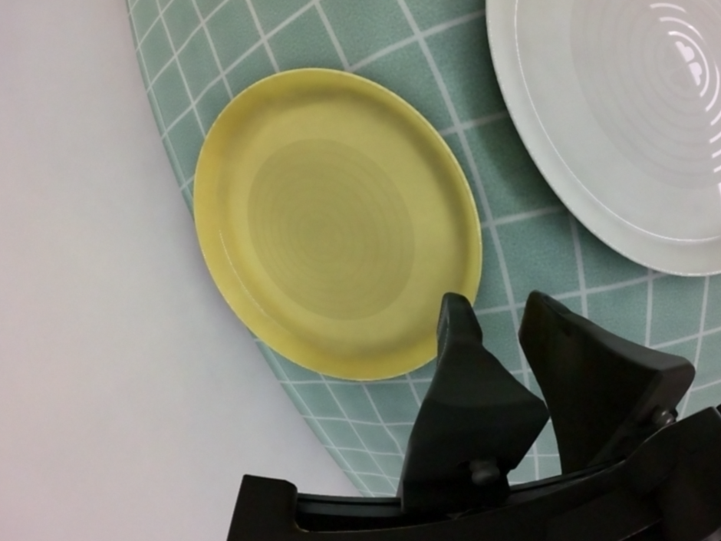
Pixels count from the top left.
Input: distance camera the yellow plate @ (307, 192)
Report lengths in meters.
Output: I'd say 0.174 meters.
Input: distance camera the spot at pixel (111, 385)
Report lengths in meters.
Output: I'd say 0.155 meters.
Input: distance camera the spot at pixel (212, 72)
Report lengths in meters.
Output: I'd say 0.168 meters.
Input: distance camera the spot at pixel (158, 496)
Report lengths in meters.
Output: I'd say 0.155 meters.
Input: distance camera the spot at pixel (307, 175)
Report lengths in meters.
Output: I'd say 0.169 meters.
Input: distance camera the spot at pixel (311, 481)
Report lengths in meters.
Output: I'd say 0.279 meters.
